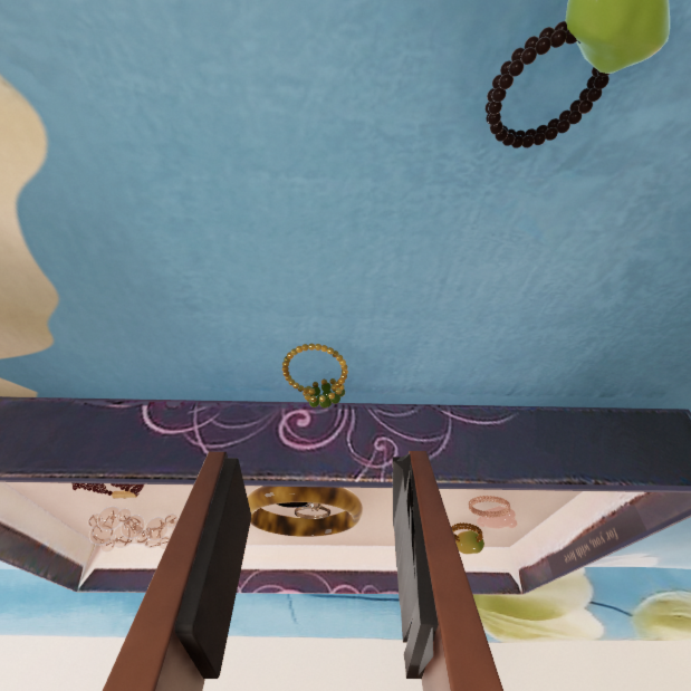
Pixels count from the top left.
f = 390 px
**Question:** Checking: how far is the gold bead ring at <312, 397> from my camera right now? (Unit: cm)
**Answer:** approximately 13 centimeters

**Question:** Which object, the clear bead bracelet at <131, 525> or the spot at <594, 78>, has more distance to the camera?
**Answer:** the clear bead bracelet at <131, 525>

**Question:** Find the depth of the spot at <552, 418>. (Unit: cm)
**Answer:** approximately 15 centimeters

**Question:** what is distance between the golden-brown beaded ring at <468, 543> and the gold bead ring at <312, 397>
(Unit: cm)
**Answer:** approximately 18 centimeters

